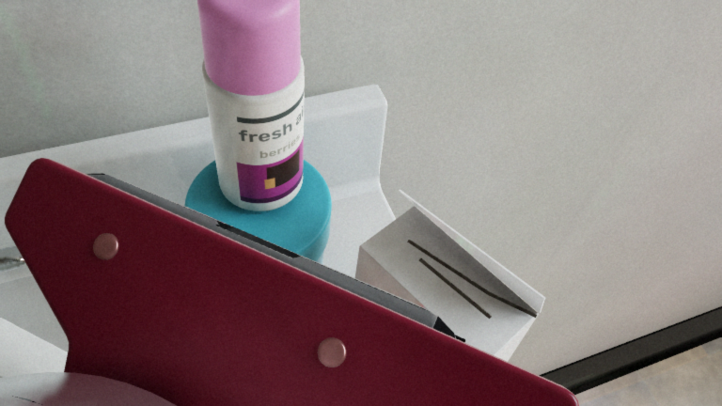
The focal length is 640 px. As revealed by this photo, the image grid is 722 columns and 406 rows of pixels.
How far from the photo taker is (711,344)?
1354mm

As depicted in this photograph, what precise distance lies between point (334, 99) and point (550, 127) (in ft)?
0.690

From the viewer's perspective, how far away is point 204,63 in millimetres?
247

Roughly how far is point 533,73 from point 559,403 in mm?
364

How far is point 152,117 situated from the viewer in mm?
337

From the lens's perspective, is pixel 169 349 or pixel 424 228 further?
pixel 424 228

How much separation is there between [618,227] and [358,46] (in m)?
0.470

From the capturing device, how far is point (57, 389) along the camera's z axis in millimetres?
87

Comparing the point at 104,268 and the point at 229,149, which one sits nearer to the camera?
the point at 104,268

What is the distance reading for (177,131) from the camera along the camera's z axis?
0.333m

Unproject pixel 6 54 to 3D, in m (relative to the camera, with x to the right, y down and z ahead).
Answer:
(-0.155, -0.065, 0.279)

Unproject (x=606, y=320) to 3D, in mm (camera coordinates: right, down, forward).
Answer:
(383, 184, 995)

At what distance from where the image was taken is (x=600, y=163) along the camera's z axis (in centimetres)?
57.1

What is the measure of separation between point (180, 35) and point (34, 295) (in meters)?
0.163

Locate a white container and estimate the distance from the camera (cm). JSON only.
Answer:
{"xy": [270, 123], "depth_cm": 25.0}

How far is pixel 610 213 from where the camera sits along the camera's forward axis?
669mm

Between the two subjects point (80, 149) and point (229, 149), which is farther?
point (80, 149)

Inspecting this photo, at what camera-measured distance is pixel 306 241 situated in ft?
0.947
